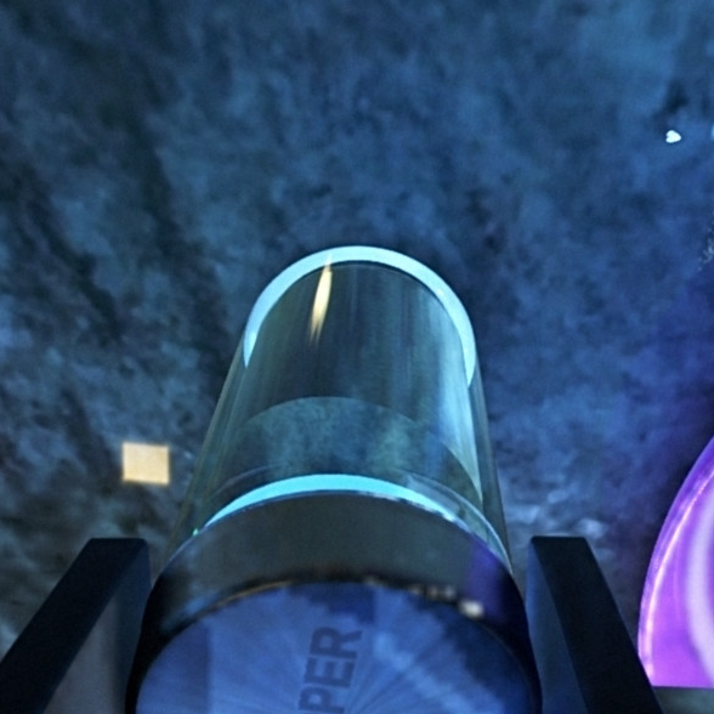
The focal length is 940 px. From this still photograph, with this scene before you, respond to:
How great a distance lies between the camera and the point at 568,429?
199 mm

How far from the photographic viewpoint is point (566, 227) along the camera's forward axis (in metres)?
0.174

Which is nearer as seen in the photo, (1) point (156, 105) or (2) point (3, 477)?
(1) point (156, 105)

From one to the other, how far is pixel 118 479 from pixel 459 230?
0.096 meters

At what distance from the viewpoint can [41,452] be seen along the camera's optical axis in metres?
0.210

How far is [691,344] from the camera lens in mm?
186

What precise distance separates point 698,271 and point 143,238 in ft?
0.349

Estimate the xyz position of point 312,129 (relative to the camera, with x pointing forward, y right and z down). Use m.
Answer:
(0.167, -0.008, -0.040)

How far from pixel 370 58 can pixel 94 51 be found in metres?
0.047

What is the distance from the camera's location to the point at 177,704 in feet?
0.326

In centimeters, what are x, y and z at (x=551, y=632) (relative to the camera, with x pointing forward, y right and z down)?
(9.7, 2.0, 2.9)

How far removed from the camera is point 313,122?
0.546 ft

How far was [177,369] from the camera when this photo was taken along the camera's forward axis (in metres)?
0.197

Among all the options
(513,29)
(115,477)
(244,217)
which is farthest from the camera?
(115,477)

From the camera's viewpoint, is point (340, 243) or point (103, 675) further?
point (340, 243)

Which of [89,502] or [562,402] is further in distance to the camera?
[89,502]

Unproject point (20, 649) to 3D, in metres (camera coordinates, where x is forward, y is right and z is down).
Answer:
(0.090, -0.031, 0.027)

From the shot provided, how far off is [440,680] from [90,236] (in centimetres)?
11.7

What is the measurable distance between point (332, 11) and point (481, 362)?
0.075 metres

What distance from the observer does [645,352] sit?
0.188 m

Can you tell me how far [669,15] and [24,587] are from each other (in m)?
0.192

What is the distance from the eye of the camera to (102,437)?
0.207 metres

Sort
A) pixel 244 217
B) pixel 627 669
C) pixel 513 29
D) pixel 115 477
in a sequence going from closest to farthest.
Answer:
pixel 627 669, pixel 513 29, pixel 244 217, pixel 115 477
